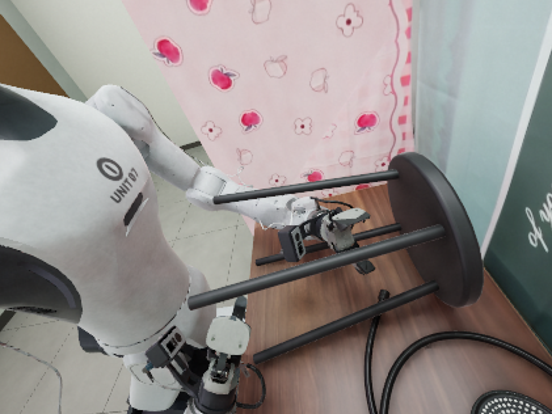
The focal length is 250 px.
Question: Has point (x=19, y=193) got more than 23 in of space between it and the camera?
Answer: Nope

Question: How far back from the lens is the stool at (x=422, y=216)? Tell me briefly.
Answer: The depth of the stool at (x=422, y=216) is 18.1 in.

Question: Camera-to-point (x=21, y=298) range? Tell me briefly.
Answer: From the lens, point (x=21, y=298) is about 12.5 in away.

